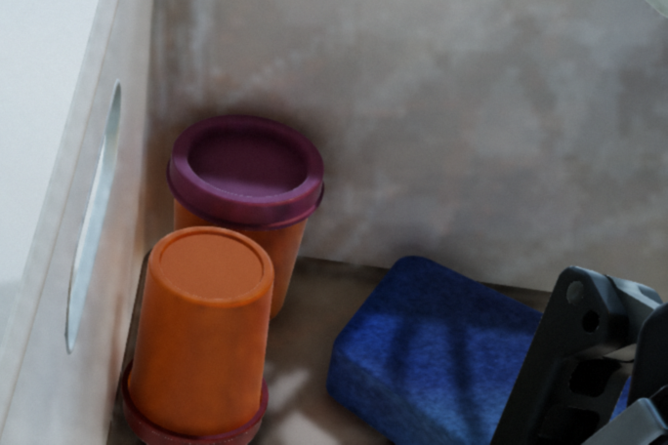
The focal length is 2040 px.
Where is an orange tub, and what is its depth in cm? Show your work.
Position in the image: (194, 278)
Edges: (189, 435), (213, 227)
Size in pixels = sqrt((213 - 189)**2 + (435 - 227)**2) = 209 px
Real size ~ 6.1 cm
Distance = focal length * real size / size in pixels = 2040 * 6.1 / 209 = 59.5 cm
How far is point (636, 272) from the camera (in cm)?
66.9
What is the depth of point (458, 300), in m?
0.641
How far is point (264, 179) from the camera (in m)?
0.622
